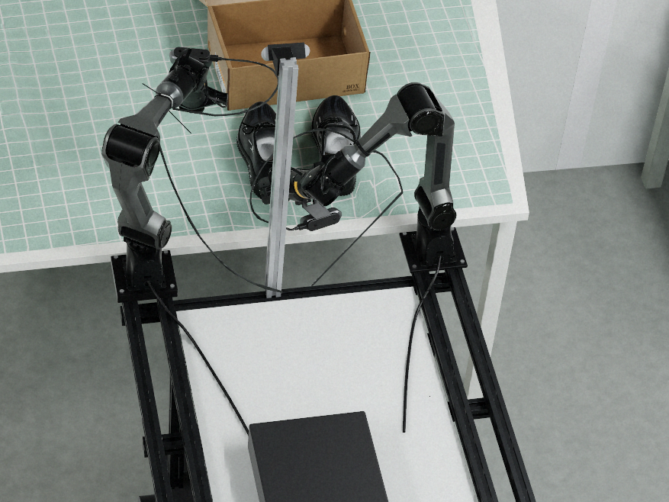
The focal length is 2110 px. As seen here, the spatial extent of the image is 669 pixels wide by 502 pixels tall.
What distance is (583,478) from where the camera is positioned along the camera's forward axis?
16.398 feet

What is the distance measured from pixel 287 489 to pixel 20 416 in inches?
48.12

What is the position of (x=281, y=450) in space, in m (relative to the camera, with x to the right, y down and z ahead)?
(-0.101, 0.381, 4.036)

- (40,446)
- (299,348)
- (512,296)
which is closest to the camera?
(299,348)

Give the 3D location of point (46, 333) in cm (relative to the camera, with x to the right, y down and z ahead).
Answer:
(-70.7, 20.1, 518.2)

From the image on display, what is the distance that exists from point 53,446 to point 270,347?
34.83 inches

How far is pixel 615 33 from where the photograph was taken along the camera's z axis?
17.537ft

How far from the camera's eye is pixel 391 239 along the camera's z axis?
547.2 cm

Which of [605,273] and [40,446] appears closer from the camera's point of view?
[40,446]

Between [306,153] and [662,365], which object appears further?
[662,365]

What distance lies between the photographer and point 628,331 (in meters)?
5.318

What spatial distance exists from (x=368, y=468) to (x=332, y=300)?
0.488 m

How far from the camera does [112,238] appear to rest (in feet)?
14.422

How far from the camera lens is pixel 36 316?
5.216 metres

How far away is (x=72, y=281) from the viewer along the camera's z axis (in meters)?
5.301

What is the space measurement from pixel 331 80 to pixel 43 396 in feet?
3.500

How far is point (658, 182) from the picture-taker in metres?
5.650
